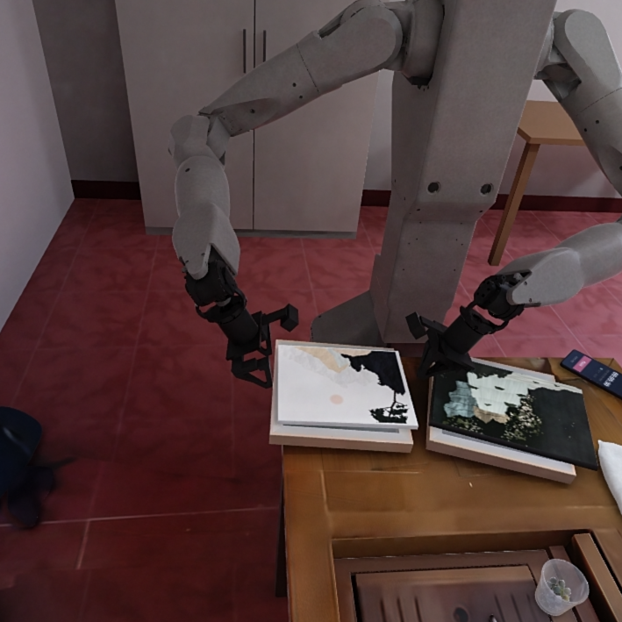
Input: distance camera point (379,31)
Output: It's 1.030 meters away.
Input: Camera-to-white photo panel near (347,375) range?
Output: It's about 1.041 meters away.
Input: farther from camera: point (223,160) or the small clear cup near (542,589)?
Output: Point (223,160) sits farther back.
